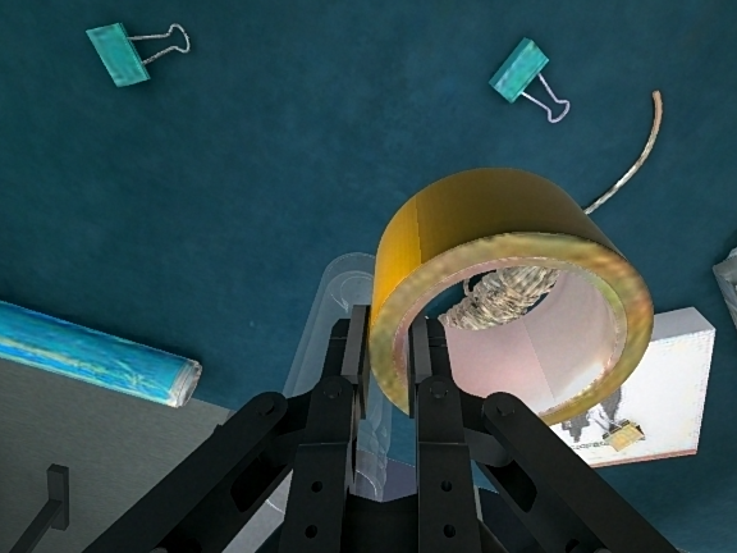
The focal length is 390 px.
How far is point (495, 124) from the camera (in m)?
0.27
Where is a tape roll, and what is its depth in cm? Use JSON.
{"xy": [613, 312], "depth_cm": 13.3}
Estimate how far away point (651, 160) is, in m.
0.28
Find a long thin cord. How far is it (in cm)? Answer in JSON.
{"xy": [596, 204], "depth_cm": 29.7}
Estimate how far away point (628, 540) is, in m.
0.08
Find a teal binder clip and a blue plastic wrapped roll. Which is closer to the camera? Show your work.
Teal binder clip: at (128, 65), depth ≈ 25.1 cm
Blue plastic wrapped roll: at (77, 355), depth ≈ 35.2 cm
Depths: 25.1 < 35.2
Closer: teal binder clip
